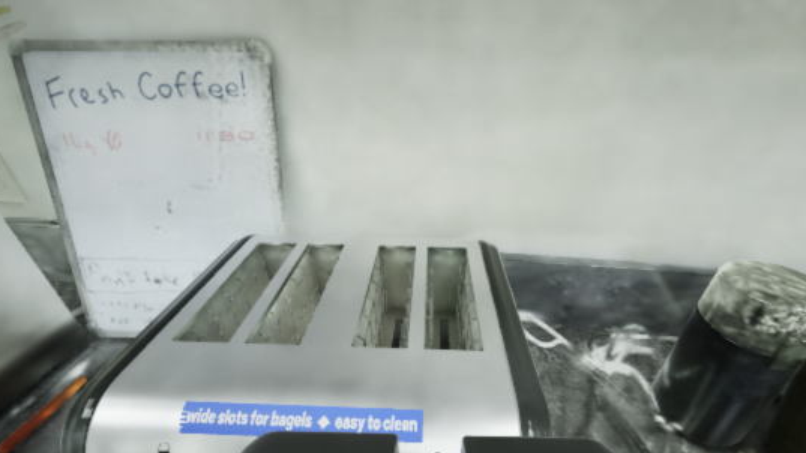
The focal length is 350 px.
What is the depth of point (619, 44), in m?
0.34
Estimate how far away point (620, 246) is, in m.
0.45
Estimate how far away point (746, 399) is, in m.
0.31
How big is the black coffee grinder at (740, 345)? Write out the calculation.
Physical size ≈ 18.7 cm
Opposite edges: (679, 430), (795, 270)
Apparent size = √((795 - 679)² + (430 - 270)²) = 198 px
